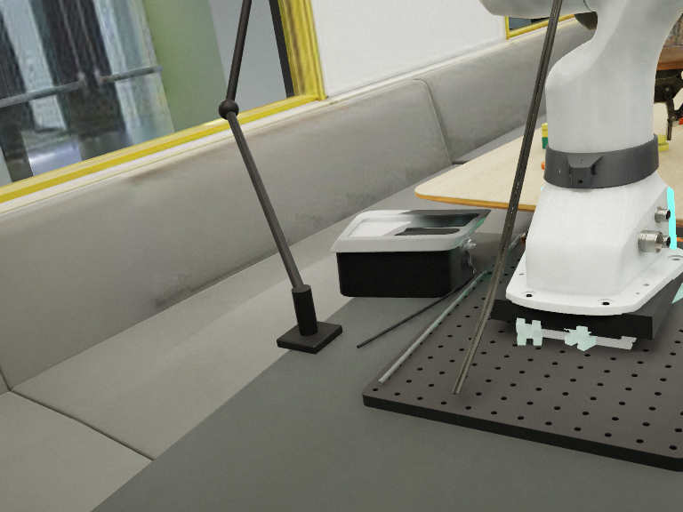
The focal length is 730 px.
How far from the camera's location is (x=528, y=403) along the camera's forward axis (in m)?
0.680

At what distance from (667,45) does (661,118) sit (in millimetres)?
387

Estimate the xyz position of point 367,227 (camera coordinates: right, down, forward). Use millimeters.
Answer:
(37, -41, 1024)

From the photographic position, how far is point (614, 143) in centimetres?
75.7

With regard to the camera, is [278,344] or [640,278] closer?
[640,278]

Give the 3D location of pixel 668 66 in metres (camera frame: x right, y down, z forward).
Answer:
(0.548, -0.318, 1.222)

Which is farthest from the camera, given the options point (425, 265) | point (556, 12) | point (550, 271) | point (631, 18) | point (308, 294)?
point (425, 265)

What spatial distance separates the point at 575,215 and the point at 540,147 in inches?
32.75

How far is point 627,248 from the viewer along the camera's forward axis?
2.413 ft

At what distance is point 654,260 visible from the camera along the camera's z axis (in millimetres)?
793

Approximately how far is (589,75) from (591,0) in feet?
0.238

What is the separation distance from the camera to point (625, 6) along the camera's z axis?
696 mm

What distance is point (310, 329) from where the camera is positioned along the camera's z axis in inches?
34.61

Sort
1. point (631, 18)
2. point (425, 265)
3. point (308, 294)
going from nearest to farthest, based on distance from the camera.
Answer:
1. point (631, 18)
2. point (308, 294)
3. point (425, 265)

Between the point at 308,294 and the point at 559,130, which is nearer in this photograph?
the point at 559,130

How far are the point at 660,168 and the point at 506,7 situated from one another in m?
0.634

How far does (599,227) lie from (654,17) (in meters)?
0.208

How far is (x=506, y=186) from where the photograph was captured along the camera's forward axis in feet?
4.335

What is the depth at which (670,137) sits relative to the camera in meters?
1.358

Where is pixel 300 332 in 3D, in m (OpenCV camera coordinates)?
(-0.050, 0.093, 0.886)

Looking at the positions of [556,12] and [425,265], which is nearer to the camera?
[556,12]

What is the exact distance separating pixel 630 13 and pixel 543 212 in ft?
0.701

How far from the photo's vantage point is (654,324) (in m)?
0.711
